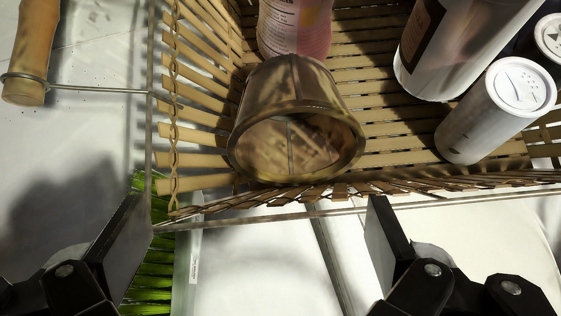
[request] closer to camera: the point at [560, 274] or the point at [295, 109]? Tell me briefly.
[reply] The point at [295, 109], by the look of it.
[request] closer to camera: the brown container at [286, 105] or the point at [355, 135]? Tell me briefly.
[reply] The brown container at [286, 105], by the look of it.
[request] closer to camera: the small white capped container at [508, 95] or the point at [281, 180]? Reply in plain English.
[reply] The small white capped container at [508, 95], by the look of it.
[request] closer to camera: the point at [559, 64] or the point at [311, 262]? Tell me briefly.
[reply] The point at [559, 64], by the look of it.
[request] Measure the straight-line distance from the point at [355, 135] to the brown container at [286, 105]. [centimetres] Roughly is fine. Tell me briefly.
[reply] About 6 centimetres apart.
